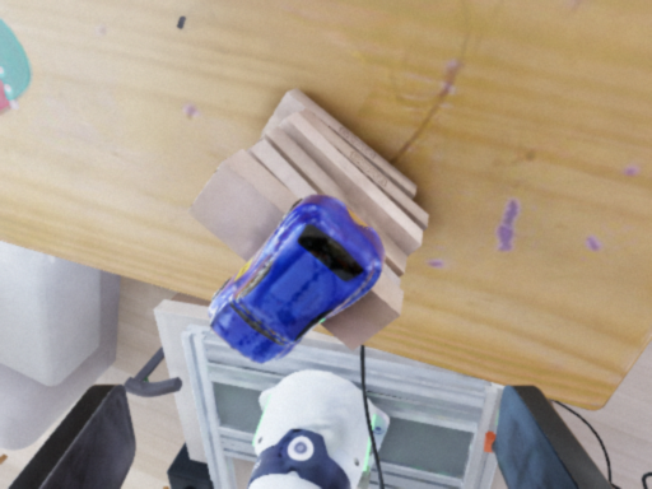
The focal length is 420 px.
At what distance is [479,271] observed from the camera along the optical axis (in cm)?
22.0

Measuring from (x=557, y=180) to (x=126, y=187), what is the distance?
23.3 centimetres

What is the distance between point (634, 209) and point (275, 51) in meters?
0.18

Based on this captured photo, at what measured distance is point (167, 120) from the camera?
0.735ft

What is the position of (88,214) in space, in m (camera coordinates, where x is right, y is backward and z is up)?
(-0.152, -0.267, 0.019)

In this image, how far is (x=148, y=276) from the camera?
279mm

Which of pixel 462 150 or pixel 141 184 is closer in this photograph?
pixel 462 150

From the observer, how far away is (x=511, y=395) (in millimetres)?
91

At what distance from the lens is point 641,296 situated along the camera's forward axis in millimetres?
205

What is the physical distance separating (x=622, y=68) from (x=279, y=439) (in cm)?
47.6

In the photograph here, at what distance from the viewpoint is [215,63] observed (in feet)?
0.67

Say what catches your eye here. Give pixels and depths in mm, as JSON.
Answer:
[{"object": "blue toy car", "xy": [320, 269], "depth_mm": 112}, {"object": "wooden block", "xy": [411, 206], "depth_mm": 189}]

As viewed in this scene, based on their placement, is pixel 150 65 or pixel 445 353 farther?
pixel 445 353

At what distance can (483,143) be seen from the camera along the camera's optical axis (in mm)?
191

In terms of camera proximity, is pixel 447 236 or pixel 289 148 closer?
pixel 289 148

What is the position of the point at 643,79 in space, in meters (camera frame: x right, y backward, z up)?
(0.126, -0.166, 0.066)

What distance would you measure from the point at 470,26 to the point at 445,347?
169mm

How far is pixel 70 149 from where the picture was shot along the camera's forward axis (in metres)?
0.25
